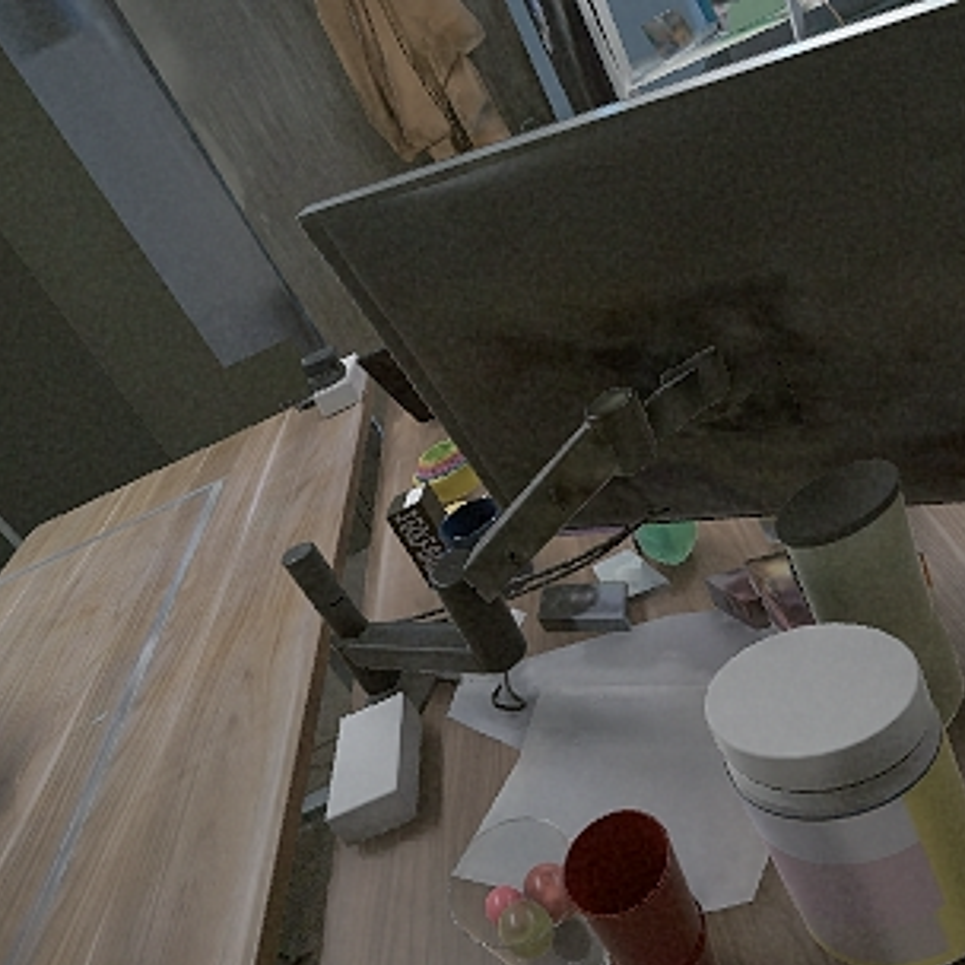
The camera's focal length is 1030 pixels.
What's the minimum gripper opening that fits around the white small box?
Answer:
~83mm
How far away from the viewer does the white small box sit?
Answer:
~918mm
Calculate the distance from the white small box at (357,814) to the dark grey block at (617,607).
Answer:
~312mm
